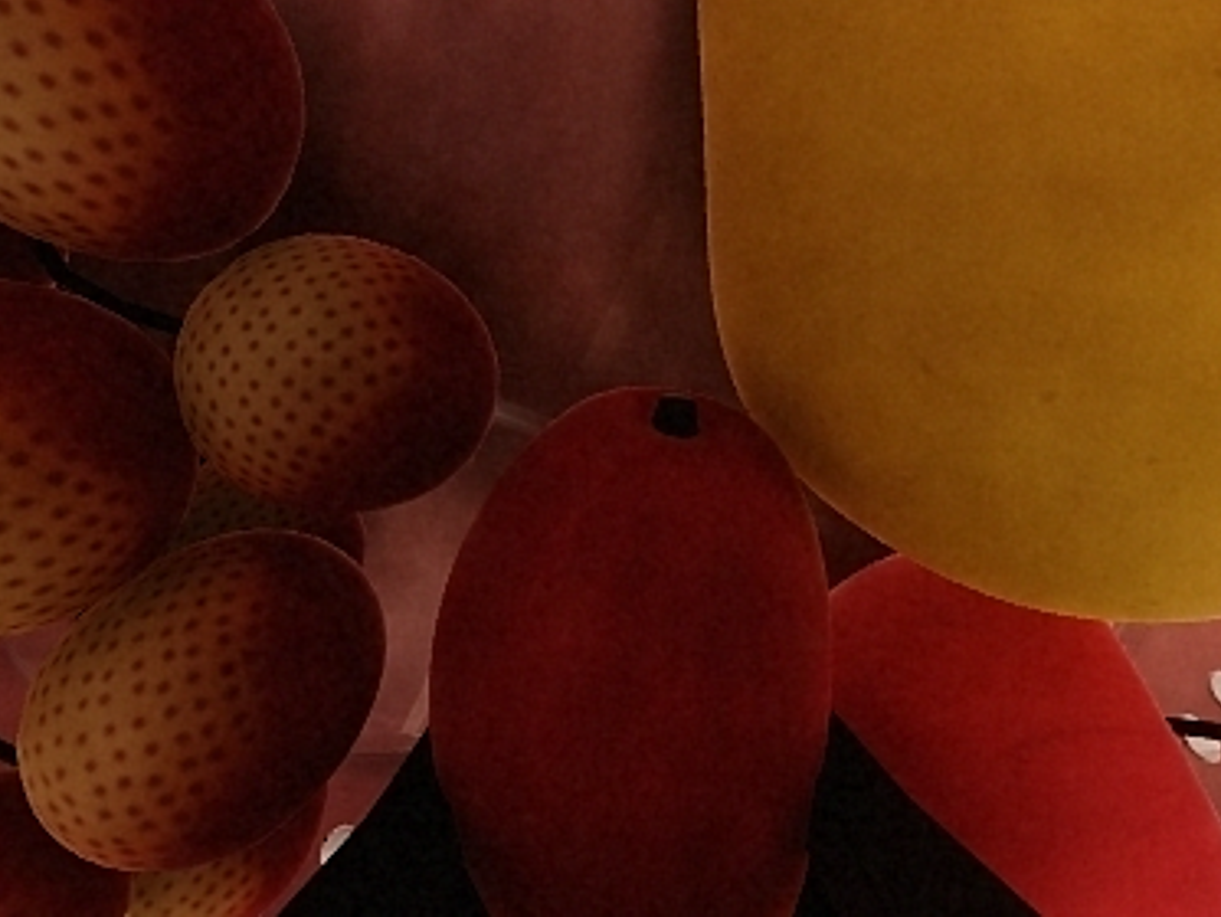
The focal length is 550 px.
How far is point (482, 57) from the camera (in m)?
0.075
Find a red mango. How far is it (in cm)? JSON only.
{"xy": [685, 548], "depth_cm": 4.6}
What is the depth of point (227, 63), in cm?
5.2
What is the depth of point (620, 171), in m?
0.082
